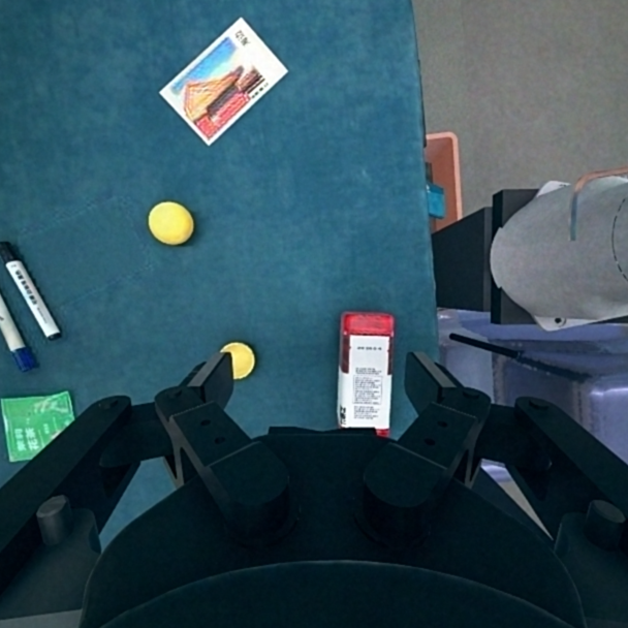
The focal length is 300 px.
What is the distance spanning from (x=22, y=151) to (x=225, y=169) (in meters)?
0.274

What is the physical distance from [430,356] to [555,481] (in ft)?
1.120

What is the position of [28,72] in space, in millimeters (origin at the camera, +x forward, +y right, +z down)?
(378, -378, -320)

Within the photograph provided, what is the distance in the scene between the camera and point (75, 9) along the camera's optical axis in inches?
14.67

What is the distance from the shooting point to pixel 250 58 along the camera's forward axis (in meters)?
0.377

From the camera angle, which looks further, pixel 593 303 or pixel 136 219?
pixel 136 219

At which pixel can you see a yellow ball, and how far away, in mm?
[167,230], 348 mm

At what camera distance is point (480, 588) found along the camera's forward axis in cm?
2.7

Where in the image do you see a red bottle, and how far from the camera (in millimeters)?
(367, 348), 345 millimeters

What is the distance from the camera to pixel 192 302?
1.310ft

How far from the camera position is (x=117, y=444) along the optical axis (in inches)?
3.68

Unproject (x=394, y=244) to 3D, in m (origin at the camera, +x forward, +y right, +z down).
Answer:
(0.396, 0.106, -0.094)

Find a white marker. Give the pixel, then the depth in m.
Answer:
[28, 290], 0.383 m

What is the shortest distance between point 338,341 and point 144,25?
0.487 meters

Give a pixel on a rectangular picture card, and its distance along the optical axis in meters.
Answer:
(237,53), 0.376 meters

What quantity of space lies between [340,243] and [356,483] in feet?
1.165

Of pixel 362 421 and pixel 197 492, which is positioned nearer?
pixel 197 492

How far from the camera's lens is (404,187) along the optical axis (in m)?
0.391

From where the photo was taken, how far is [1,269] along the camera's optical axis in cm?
39.5

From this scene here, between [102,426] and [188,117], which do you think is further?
[188,117]

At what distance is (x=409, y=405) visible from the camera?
410 mm
